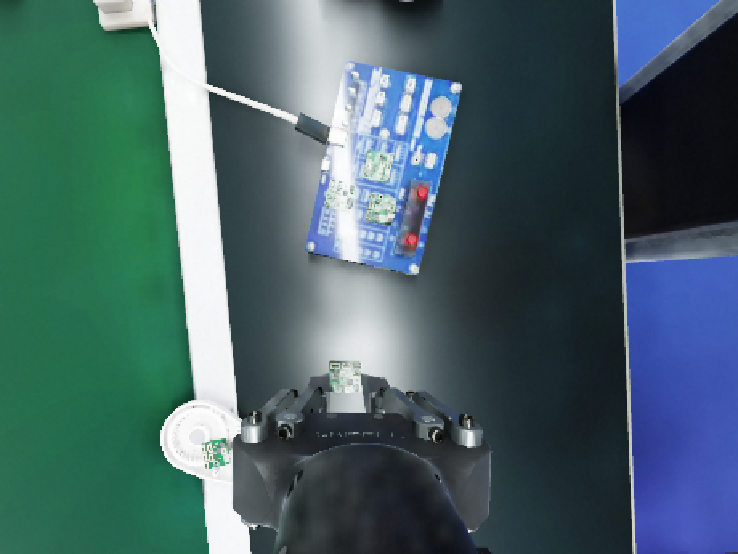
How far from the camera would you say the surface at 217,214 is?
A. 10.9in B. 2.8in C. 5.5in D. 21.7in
A.
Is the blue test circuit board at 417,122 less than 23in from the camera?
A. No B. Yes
B.
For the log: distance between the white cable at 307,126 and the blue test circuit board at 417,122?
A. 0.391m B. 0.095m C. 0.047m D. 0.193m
B.
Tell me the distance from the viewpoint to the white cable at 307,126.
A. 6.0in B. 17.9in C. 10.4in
C.
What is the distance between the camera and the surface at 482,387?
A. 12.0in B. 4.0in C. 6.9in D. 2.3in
A.
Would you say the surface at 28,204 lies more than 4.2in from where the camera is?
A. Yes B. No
A.
